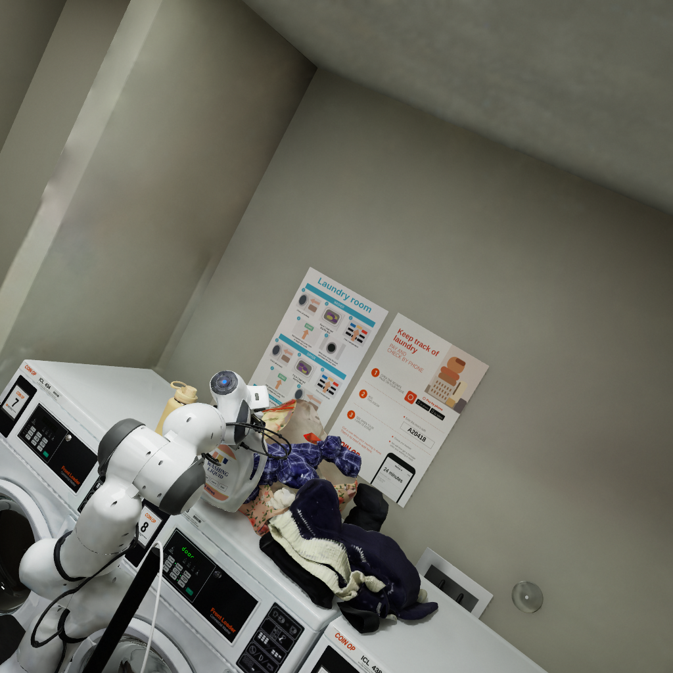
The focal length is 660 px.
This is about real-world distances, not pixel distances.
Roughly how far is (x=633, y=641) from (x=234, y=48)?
8.060 feet

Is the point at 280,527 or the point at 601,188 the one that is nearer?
the point at 280,527

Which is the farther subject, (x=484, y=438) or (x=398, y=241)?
(x=398, y=241)

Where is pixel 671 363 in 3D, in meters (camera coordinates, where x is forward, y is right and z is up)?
(2.125, 1.082, -0.086)

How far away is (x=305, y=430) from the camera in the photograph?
2.378m

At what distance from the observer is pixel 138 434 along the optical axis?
1239 millimetres

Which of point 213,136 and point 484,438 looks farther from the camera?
point 213,136

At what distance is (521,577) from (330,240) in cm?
145.0

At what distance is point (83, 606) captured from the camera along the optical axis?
1.311 meters

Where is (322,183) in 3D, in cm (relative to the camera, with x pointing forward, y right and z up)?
(271.7, -5.8, 63.1)

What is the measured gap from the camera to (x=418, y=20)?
64.87 inches

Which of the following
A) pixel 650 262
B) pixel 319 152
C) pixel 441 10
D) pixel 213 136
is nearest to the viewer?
pixel 441 10

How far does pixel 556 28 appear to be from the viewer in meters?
1.306

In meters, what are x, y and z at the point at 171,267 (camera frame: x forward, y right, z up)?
(2.720, -0.681, 0.287)

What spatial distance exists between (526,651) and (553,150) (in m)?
1.684

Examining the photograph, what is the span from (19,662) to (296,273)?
1742 mm

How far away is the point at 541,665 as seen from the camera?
2.219m

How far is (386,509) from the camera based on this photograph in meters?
2.192

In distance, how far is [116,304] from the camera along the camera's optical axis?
2605mm

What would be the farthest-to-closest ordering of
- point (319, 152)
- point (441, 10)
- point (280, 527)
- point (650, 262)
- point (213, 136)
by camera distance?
point (319, 152) → point (213, 136) → point (650, 262) → point (280, 527) → point (441, 10)

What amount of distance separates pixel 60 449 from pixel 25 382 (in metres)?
0.300

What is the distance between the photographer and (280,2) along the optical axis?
2132 mm

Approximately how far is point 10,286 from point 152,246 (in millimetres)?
531
